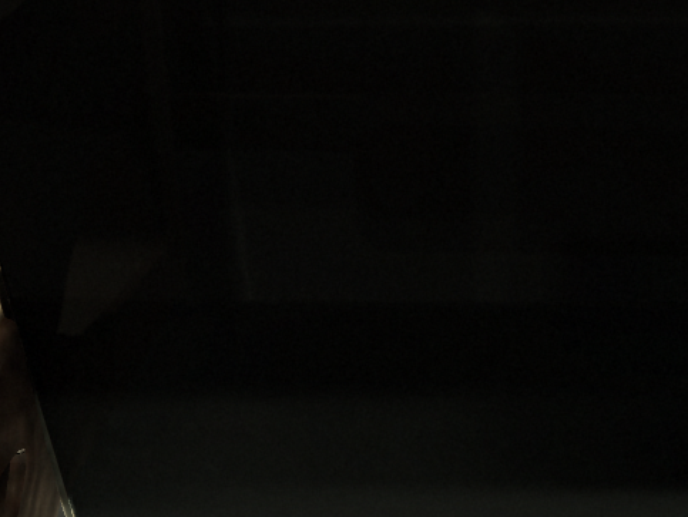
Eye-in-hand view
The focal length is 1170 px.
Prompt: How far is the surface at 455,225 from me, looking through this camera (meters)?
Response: Approx. 0.085 m.

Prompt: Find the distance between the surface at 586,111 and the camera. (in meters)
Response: Approx. 0.078 m.

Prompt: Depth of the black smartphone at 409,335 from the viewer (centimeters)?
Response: Approx. 9.3 cm.

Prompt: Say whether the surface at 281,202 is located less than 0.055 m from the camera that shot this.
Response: No.

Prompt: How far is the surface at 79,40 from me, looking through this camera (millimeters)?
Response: Approx. 77 mm.

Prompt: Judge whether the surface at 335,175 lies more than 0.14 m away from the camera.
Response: No.

